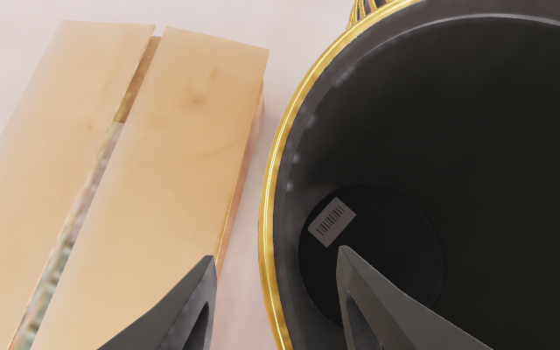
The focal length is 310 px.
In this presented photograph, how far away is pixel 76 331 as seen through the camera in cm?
35.9

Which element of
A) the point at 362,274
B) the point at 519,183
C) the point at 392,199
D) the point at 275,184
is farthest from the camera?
the point at 392,199

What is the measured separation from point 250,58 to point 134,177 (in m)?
0.25

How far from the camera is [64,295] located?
1.197 feet

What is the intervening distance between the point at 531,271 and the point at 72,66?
0.64 m

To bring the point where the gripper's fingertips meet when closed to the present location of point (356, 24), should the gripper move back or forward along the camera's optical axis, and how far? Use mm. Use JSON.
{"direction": "forward", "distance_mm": 29}

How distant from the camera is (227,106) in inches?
18.25

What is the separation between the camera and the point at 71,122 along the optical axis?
0.45 m

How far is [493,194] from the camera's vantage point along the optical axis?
28.3 cm

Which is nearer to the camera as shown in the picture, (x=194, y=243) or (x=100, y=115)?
(x=194, y=243)

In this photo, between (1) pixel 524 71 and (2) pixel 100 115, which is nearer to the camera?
(1) pixel 524 71

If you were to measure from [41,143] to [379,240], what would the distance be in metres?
0.48

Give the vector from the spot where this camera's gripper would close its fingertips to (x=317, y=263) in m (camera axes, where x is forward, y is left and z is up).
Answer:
(0.257, -0.045, -0.074)

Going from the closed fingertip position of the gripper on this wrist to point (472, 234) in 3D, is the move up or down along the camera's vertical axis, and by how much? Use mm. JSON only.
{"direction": "down", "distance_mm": 32}

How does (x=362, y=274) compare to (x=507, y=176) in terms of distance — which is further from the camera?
(x=507, y=176)

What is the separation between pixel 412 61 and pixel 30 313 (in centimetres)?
49.6

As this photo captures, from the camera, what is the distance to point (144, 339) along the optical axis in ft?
0.20

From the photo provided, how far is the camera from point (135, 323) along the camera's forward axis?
6.6 centimetres

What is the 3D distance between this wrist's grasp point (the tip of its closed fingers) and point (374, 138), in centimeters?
19.9

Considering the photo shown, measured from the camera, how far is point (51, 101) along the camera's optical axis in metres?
0.47

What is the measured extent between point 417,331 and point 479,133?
0.802 ft

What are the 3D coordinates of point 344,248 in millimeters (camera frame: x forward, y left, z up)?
(101, -21, -24)

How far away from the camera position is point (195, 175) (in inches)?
16.90

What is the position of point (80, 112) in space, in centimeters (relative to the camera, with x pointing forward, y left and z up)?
(45.0, 29.2, 9.1)

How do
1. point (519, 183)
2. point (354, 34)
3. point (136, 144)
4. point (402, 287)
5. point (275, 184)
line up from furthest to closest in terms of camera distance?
point (136, 144)
point (402, 287)
point (519, 183)
point (354, 34)
point (275, 184)

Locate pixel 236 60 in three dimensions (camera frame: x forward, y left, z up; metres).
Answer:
(0.485, 0.068, 0.180)

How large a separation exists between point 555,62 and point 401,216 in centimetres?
23.6
